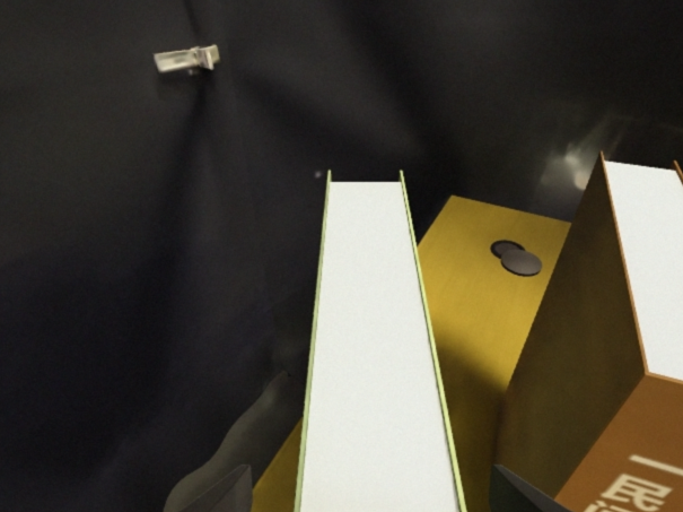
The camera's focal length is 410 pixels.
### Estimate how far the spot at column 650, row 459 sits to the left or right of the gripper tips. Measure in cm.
right by 9.9 cm

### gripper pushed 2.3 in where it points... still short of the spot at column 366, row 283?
no

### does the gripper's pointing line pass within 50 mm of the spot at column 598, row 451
no

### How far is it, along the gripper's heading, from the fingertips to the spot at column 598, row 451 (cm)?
2.0 cm

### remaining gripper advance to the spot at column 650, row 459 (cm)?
1.4 cm

